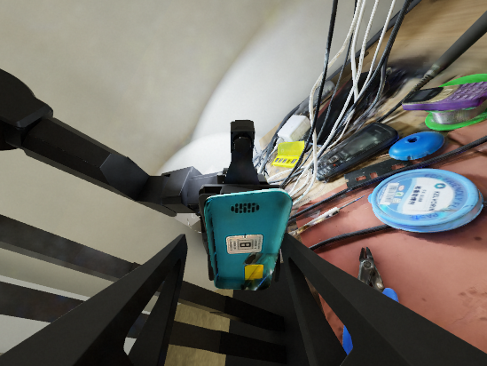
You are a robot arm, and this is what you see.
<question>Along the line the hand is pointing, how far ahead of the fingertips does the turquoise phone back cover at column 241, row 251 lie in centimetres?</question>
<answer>0.8 centimeters</answer>
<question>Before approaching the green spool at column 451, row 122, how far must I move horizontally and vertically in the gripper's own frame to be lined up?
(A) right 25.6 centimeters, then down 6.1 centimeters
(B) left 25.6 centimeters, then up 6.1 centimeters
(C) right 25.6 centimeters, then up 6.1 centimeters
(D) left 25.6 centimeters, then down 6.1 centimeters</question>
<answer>C</answer>
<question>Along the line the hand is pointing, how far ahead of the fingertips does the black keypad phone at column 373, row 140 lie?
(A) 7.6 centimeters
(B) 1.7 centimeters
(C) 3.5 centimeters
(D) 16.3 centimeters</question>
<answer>D</answer>
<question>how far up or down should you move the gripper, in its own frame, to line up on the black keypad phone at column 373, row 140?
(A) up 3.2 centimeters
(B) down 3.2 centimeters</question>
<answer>A</answer>
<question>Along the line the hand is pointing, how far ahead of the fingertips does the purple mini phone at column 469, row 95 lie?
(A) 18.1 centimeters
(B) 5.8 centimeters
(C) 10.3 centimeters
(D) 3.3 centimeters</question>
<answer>C</answer>
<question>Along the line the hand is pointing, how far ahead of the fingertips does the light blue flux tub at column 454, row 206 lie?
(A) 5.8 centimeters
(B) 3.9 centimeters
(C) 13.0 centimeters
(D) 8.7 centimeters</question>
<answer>B</answer>
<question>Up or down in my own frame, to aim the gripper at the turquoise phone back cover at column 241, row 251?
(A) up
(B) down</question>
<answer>B</answer>
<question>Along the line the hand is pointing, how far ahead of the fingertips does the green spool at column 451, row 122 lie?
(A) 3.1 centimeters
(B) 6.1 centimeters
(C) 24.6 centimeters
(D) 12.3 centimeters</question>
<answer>D</answer>
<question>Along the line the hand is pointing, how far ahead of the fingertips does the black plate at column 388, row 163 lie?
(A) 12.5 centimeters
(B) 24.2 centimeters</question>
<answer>A</answer>
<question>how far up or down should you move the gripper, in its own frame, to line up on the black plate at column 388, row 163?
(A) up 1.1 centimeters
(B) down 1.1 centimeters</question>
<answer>A</answer>
